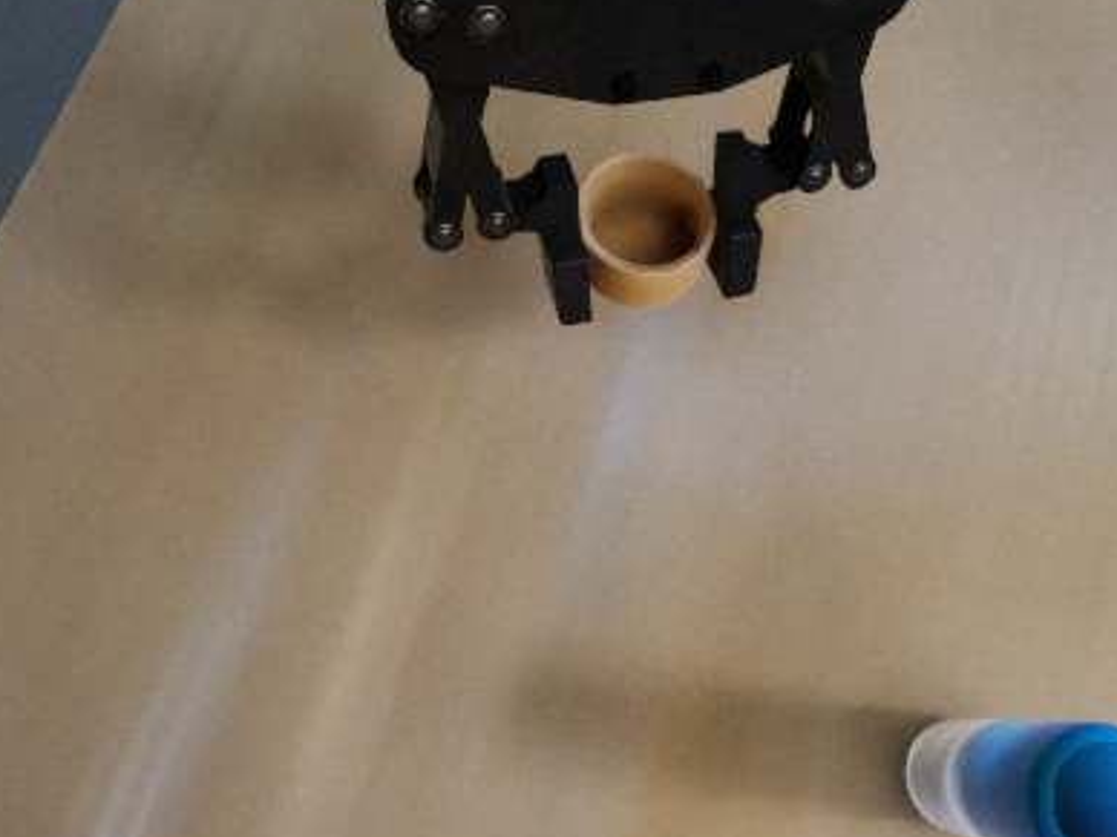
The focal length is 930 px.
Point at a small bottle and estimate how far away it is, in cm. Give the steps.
Position in the image: (937, 792)
Edge pixels: (945, 828), (972, 719)
Apparent size = √((972 - 945)² + (828 - 719)²) = 112 px
Physical size ≈ 2.5 cm
Distance = focal length · physical size / apparent size = 930 · 2.5 / 112 = 20.8 cm
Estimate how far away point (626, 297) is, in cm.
20.6
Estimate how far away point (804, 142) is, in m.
0.194
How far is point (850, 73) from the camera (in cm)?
17.6
